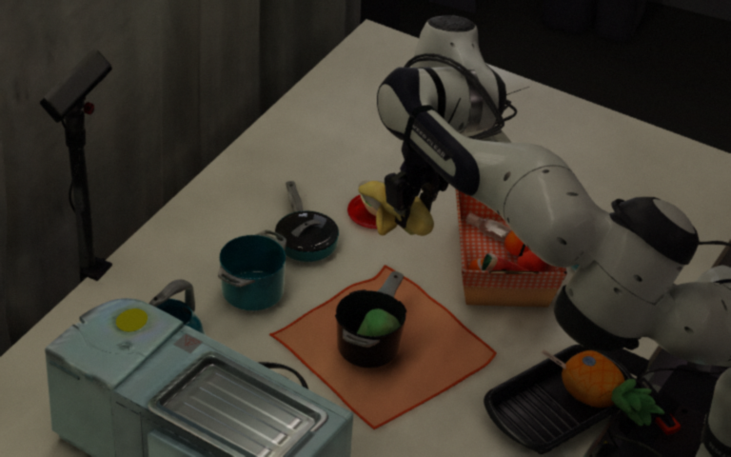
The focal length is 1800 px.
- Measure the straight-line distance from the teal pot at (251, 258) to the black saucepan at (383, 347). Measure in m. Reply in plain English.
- Just about 0.33m.
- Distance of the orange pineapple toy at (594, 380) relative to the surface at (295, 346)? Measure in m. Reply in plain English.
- Just about 0.50m.
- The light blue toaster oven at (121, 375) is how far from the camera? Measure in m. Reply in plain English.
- Looks like 2.66m.
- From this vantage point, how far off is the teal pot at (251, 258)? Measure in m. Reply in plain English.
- The teal pot at (251, 258) sits about 3.14m away.
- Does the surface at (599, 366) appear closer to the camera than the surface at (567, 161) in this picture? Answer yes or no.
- Yes
